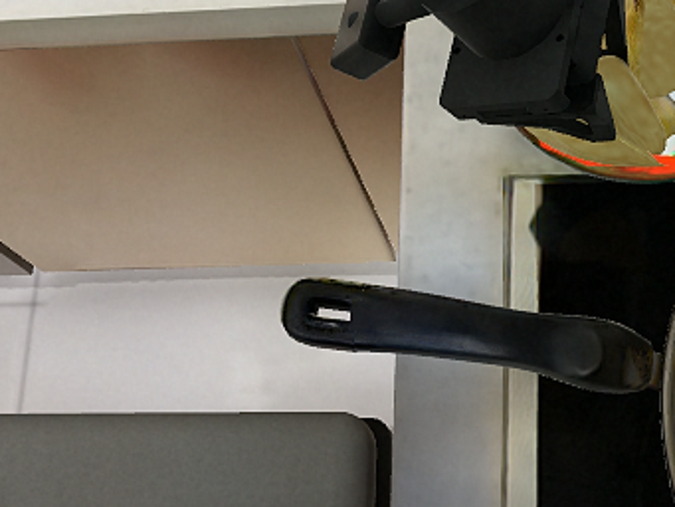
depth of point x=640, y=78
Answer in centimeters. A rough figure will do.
70 centimeters

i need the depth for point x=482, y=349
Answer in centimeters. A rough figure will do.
55 centimeters

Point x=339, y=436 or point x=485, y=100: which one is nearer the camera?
Point x=485, y=100

